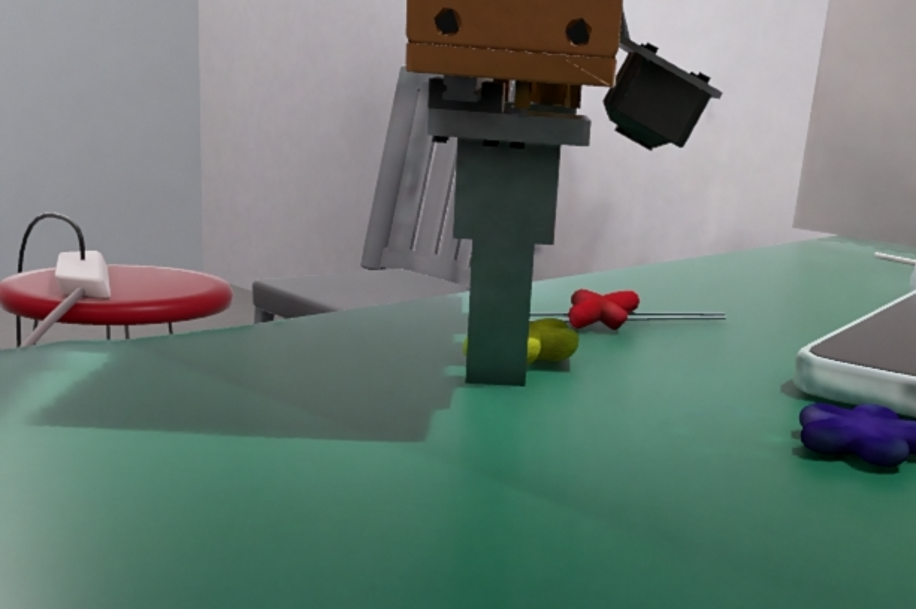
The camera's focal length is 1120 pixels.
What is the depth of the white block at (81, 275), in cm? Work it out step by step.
Actual size ≈ 7.3 cm
Endpoints: (55, 275), (107, 275)
Size in pixels = 107 - 55 = 52 px
Distance = focal length · actual size / size in pixels = 1120 · 7.3 / 52 = 157.2 cm
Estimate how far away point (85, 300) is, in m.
1.586
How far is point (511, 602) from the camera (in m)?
0.178
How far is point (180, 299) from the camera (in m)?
1.642
